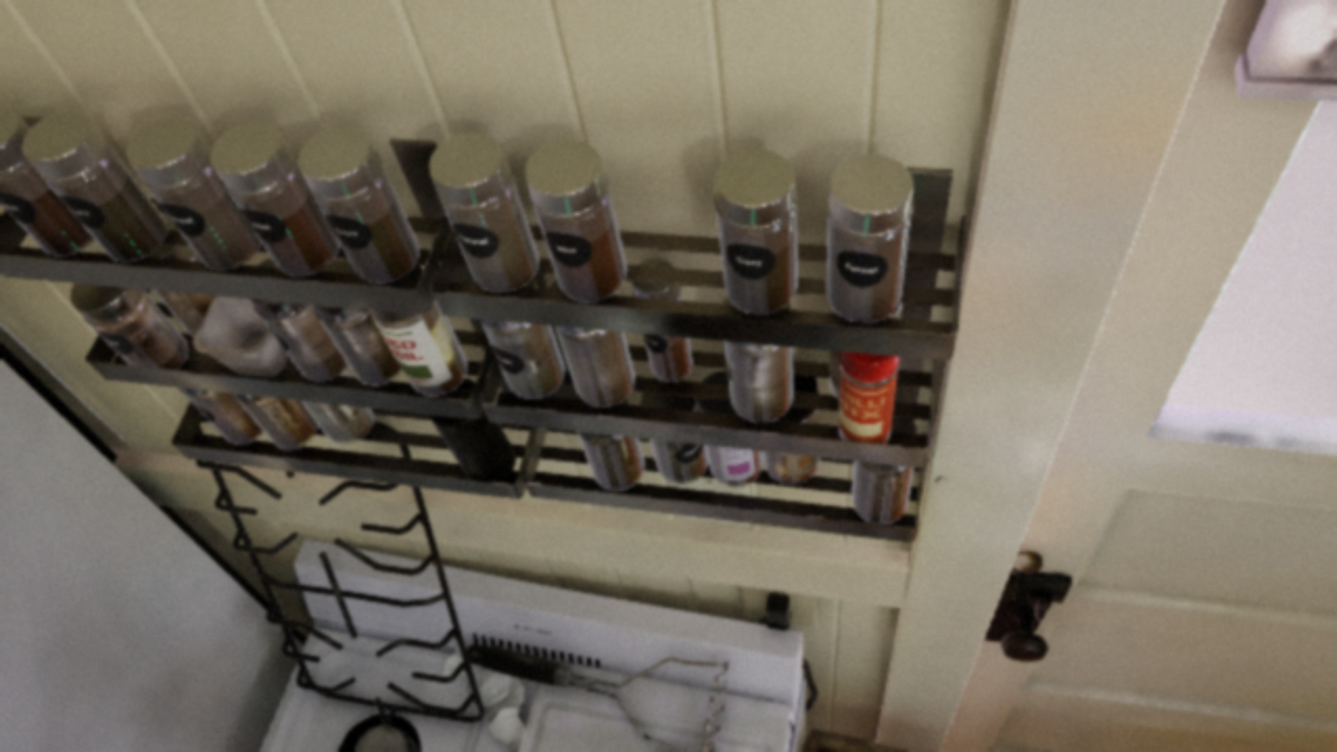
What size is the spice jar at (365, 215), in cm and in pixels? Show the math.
True size ≈ 10.1 cm
Opposite edges: (323, 131), (397, 279)
Apparent size = √((397 - 323)² + (279 - 131)²) = 165 px
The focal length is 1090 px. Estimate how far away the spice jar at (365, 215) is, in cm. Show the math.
Distance = focal length × true size / apparent size = 1090 × 10.1 / 165 = 66.7 cm
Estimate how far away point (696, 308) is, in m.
0.644
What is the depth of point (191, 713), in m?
1.212
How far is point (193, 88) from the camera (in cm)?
66.3
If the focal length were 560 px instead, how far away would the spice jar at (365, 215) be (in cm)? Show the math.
Distance = focal length × true size / apparent size = 560 × 10.1 / 165 = 34.3 cm
